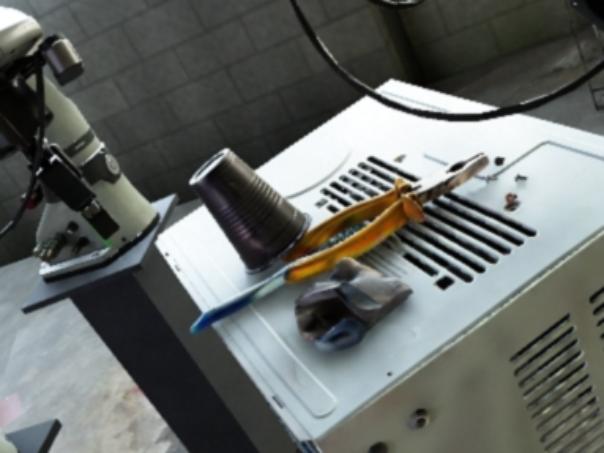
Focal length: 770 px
More than 31 centimeters between the camera and the yellow handled pliers at (395, 209)? (Y/N) -> Y
How far away does the spot at (295, 390) sit from the point where this was shot? -> Roughly 54.3 centimeters.
Is the spot at (46, 269) located more distant from the camera compared to the black plastic cup at (275, 223)? (Y/N) -> Y
Distance of the spot at (156, 281) from the lens? -> Its depth is about 131.3 centimeters.
Guess how far the spot at (201, 261) is from the lens. -> Close to 78.0 centimeters.
